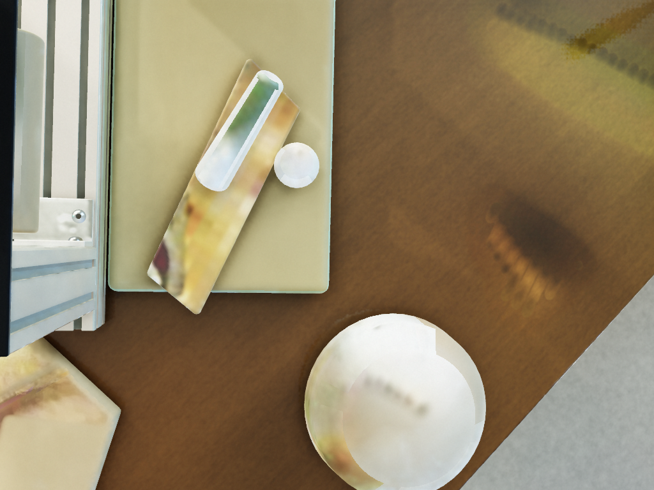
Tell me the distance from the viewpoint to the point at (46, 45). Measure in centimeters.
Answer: Around 51.1 cm
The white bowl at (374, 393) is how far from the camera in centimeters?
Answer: Around 52.5 cm
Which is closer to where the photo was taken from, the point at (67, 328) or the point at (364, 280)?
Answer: The point at (67, 328)
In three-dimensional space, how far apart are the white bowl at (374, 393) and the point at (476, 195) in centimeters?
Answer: Around 22.2 cm
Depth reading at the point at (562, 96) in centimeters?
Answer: Around 63.7 cm
